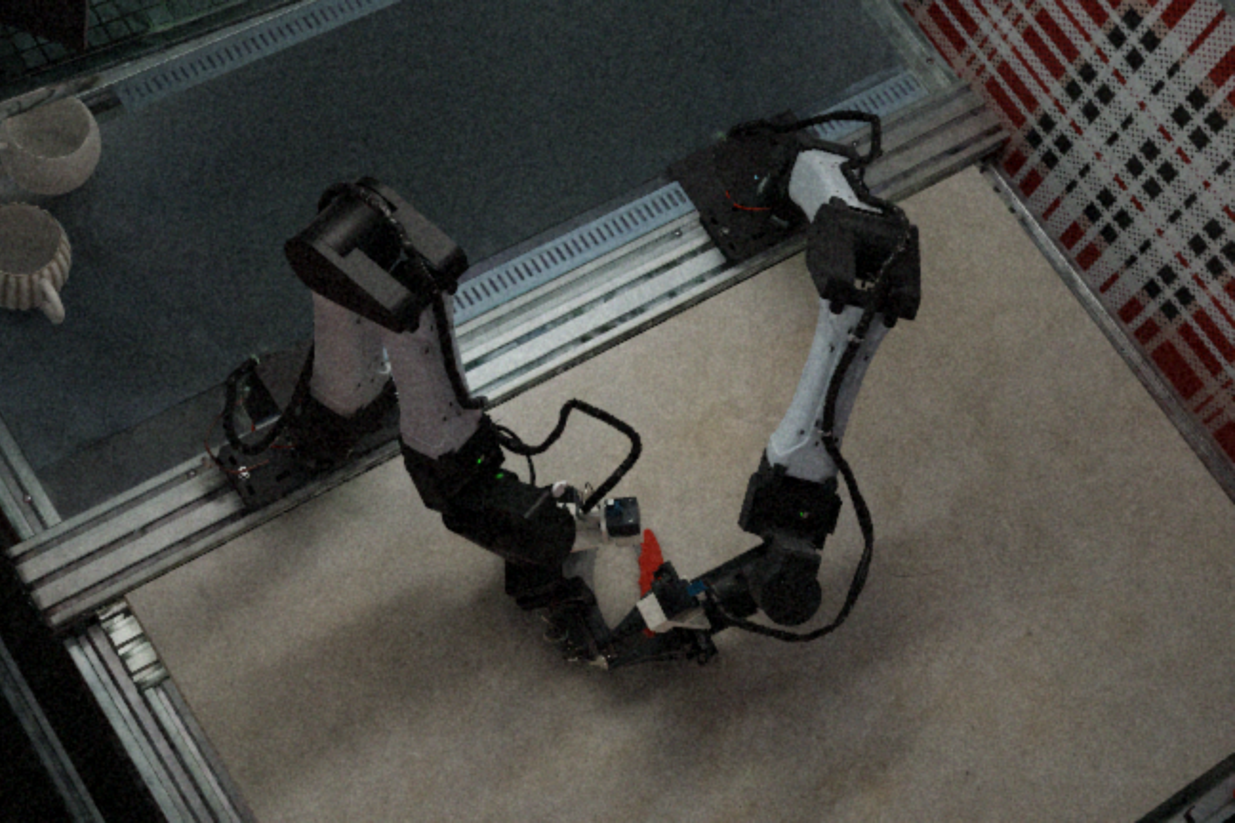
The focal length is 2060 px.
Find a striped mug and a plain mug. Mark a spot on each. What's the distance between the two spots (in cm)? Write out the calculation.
Striped mug: pixel (12, 244), depth ≈ 207.5 cm
Plain mug: pixel (50, 134), depth ≈ 213.7 cm
Offset in the image plane ≈ 12.2 cm
Depth offset = 213.7 - 207.5 = 6.2 cm
Distance = √(offset in the image plane² + depth offset²) = √(12.2² + 6.2²) = 13.7 cm
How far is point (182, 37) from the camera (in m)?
1.774
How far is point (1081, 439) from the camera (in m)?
2.259
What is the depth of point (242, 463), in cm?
202.4
